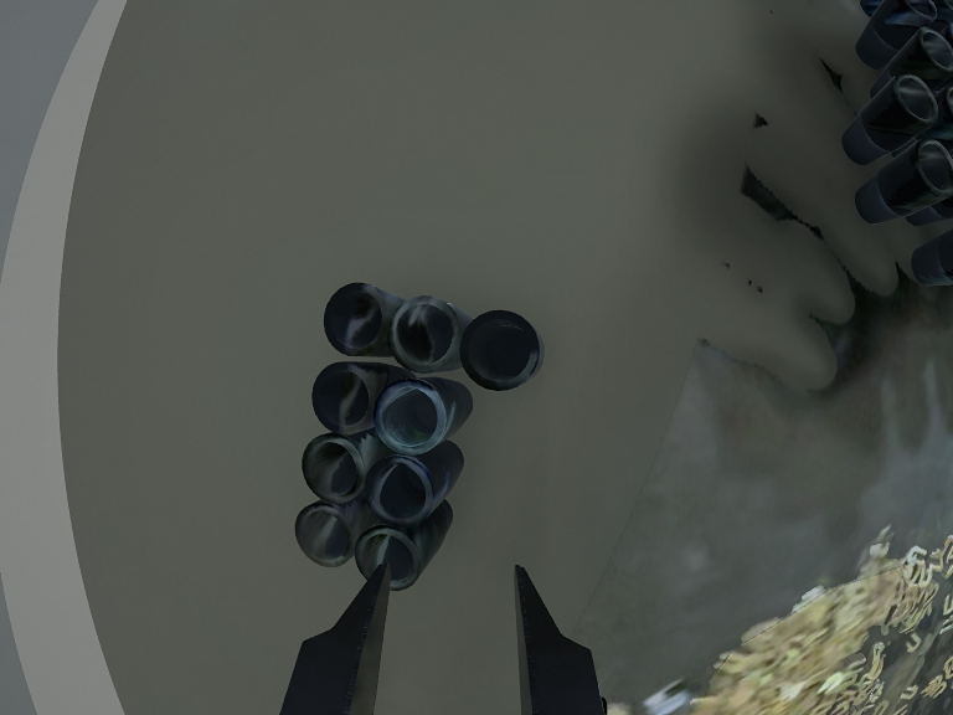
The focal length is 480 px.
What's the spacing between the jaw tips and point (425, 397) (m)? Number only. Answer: 0.073
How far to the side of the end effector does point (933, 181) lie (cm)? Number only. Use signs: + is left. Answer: -18.5
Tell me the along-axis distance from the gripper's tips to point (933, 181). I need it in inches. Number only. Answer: 1.7
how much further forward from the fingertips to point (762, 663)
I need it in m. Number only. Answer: 0.011
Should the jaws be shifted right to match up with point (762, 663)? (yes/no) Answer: Yes
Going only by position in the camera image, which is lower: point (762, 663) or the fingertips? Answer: Point (762, 663)
